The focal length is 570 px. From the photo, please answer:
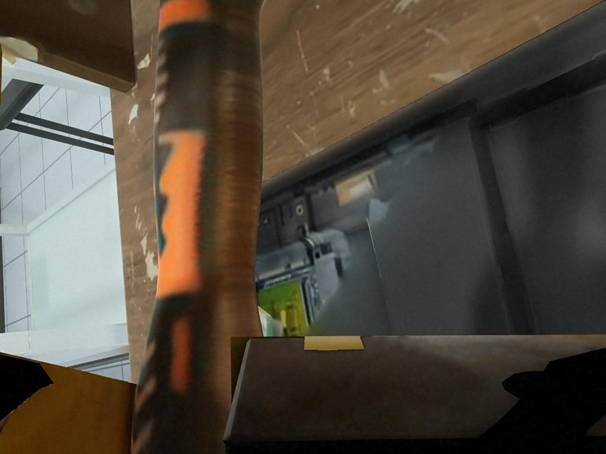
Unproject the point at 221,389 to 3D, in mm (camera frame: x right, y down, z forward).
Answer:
(-10, 21, 72)

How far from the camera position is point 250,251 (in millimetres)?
79

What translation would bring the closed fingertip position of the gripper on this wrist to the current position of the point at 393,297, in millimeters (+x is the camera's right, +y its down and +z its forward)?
(39, -13, 67)

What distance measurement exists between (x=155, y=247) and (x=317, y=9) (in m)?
0.157

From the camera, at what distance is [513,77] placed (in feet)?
0.443

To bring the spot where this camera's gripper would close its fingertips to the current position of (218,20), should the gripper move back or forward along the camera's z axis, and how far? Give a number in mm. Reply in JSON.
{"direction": "back", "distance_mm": 17}

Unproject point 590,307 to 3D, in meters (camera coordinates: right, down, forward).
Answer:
(0.065, 0.018, 0.128)

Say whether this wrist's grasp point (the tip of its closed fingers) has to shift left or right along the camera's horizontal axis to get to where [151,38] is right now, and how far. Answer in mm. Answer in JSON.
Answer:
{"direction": "left", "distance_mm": 74}

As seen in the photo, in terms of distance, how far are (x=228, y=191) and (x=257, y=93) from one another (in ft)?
0.050

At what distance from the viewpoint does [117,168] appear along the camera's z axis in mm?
353

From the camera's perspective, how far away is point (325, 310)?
0.188m

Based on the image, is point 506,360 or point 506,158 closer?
point 506,360

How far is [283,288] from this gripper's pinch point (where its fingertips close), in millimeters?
110

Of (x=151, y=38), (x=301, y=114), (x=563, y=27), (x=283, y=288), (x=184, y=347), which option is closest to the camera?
(x=184, y=347)

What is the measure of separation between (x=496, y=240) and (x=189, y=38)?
0.310 feet

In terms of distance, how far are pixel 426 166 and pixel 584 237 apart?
44 millimetres

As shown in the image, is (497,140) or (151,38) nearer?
(497,140)

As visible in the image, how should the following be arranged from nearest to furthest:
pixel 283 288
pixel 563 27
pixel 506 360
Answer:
pixel 506 360 → pixel 563 27 → pixel 283 288

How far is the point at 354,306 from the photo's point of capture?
17.9 cm

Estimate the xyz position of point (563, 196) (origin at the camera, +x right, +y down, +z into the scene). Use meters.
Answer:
(0.061, -0.007, 0.134)

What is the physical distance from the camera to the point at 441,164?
15.2 centimetres

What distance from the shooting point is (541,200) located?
0.451 feet

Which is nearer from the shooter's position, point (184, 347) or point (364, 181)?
point (184, 347)

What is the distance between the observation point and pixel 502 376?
0.028m

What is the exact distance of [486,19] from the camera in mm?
175
